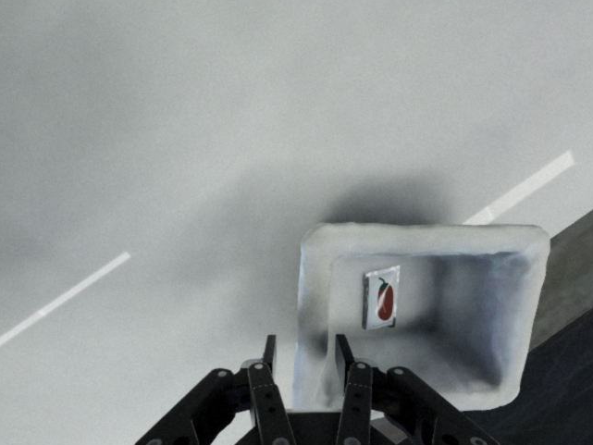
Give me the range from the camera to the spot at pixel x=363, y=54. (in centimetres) Around 27.2 centimetres.
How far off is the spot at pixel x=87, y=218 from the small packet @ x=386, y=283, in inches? Approximately 10.4 inches.
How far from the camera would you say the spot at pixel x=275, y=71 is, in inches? Roughly 10.3 inches.
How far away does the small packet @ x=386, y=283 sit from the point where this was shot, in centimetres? Around 28.1 centimetres.
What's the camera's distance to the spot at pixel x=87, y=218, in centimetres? It's 24.7 centimetres away.
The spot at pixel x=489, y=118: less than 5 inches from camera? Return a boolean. False
